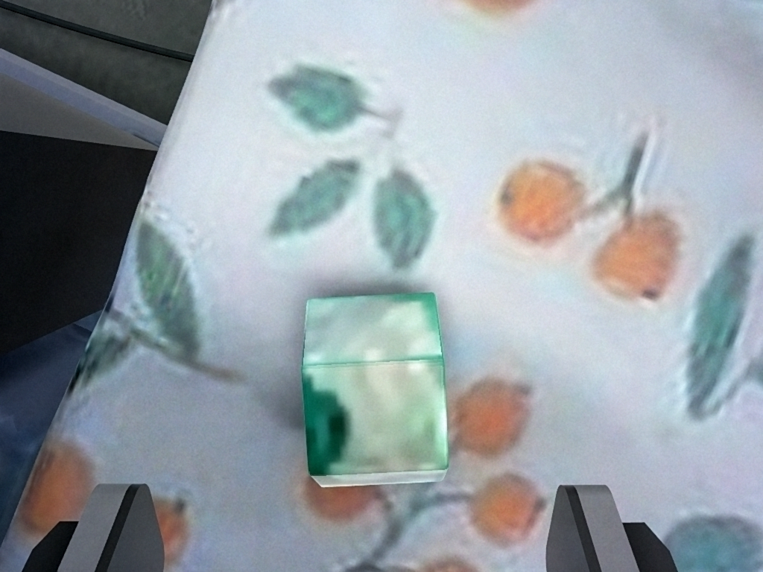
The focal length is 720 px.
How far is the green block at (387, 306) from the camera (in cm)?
17.0
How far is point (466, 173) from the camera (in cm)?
18.9
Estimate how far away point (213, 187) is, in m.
0.19
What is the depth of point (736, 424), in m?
0.20
